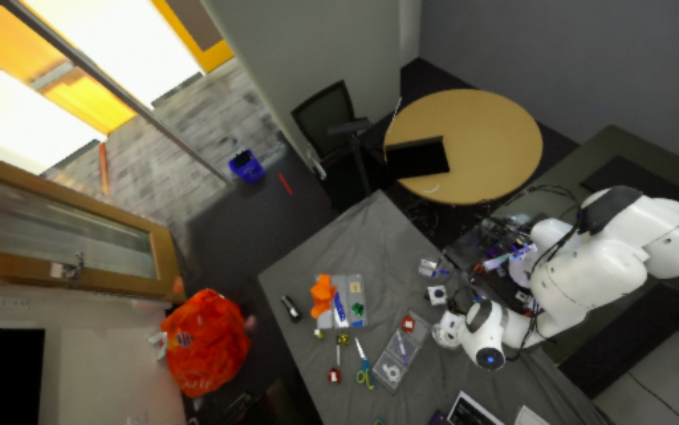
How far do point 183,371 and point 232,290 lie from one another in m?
0.667

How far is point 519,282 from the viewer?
0.995 metres

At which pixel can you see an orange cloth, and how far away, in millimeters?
(325, 295), 1131 millimeters

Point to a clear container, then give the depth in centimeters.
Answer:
(326, 320), 112.6 centimeters

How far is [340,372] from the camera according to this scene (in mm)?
1087

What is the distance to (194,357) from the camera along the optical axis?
1.687m

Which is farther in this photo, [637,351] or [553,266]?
[637,351]

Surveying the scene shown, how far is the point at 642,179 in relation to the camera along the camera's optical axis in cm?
110.4

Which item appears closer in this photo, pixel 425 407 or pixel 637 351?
pixel 425 407

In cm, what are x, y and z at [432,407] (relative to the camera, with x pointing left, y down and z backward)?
(-38.7, 80.5, -96.0)

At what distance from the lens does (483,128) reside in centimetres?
147.4

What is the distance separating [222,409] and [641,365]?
2.703 meters

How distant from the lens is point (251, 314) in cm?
205.0

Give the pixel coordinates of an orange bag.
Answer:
[204,324]

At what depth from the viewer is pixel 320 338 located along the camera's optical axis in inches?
44.94

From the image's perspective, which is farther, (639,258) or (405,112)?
(405,112)

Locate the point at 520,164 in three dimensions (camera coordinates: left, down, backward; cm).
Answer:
(-103.1, -27.6, -131.9)

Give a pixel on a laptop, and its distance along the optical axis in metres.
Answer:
(415, 153), 1.486 metres

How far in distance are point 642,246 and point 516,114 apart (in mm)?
1363

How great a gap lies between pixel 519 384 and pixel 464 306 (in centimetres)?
32.4

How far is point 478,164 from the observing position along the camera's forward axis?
138.1 centimetres
